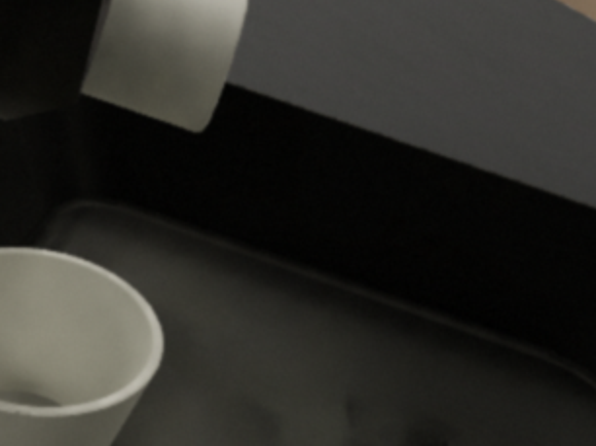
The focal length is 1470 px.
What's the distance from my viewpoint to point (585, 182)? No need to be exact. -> 13 inches
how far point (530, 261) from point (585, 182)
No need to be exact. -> 3 inches
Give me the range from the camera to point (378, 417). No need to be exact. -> 10 inches
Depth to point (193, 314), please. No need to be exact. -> 10 inches
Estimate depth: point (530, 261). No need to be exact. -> 10 inches
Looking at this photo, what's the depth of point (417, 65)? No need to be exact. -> 14 inches
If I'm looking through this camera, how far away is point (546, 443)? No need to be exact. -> 10 inches
